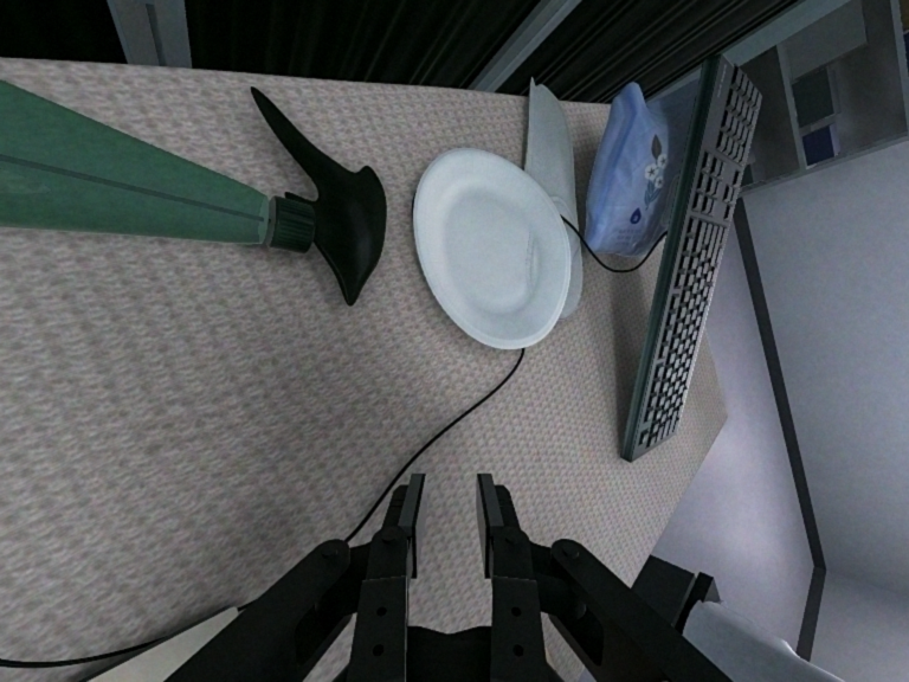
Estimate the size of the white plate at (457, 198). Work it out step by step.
Physical span ≈ 17.9 cm
Edge pixels: (491, 153), (491, 346)
Apparent span = 346 - 153 = 193 px
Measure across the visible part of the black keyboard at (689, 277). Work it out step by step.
Physical span ≈ 42.6 cm
Edge pixels: (653, 448), (736, 63)
Apparent span = √((736 - 653)² + (448 - 63)²) = 394 px
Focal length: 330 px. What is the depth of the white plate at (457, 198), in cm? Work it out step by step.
Distance from the camera = focal length · physical span / apparent span = 330 · 17.9 / 193 = 30.6 cm
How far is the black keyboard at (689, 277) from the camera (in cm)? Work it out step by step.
Distance from the camera = focal length · physical span / apparent span = 330 · 42.6 / 394 = 35.7 cm
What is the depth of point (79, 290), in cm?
16.9
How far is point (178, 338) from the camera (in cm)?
18.9
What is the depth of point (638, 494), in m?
0.44
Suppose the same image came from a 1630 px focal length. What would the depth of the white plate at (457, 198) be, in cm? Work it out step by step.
Distance from the camera = focal length · physical span / apparent span = 1630 · 17.9 / 193 = 151.2 cm
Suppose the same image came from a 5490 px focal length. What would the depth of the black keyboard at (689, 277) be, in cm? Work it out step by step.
Distance from the camera = focal length · physical span / apparent span = 5490 · 42.6 / 394 = 593.6 cm
